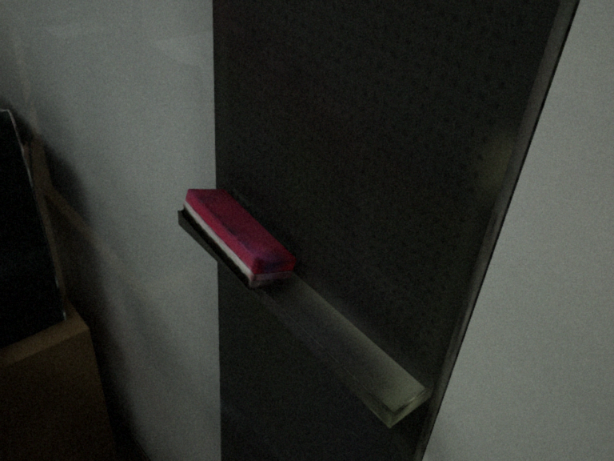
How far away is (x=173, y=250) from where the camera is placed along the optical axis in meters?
0.82

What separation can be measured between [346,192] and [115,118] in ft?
1.45

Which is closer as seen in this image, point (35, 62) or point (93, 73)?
point (93, 73)

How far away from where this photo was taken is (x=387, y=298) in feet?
1.66

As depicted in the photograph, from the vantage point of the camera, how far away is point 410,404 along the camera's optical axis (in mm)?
483

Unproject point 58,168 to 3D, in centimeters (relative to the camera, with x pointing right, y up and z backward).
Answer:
(-43.6, 10.9, -110.6)

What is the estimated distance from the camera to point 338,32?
0.44m

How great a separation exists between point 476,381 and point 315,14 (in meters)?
0.29

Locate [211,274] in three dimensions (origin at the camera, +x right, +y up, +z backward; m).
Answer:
(-0.115, -0.054, -0.760)

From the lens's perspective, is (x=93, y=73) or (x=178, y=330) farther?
(x=178, y=330)

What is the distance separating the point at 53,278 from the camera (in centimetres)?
106.7

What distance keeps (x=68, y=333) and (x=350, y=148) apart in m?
0.82

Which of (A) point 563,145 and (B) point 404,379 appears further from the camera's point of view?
(B) point 404,379

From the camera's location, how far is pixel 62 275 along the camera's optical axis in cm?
138.9

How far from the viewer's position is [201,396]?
956 mm

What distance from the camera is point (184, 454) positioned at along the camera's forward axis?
1.15 meters

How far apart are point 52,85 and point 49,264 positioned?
11.54 inches
